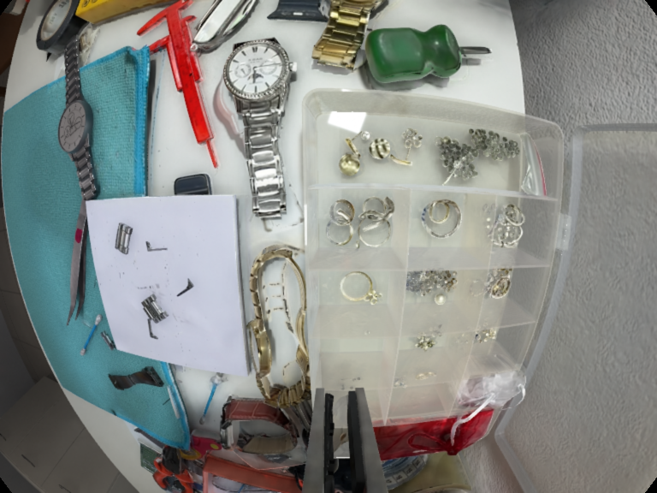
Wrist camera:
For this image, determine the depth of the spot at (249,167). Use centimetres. About 14.1 centimetres
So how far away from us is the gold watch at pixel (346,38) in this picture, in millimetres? About 112 millimetres
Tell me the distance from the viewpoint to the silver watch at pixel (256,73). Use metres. About 0.120 metres
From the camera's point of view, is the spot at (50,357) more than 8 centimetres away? Yes
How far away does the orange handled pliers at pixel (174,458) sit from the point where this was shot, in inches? About 8.0 inches
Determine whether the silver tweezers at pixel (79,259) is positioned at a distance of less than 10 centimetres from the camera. No
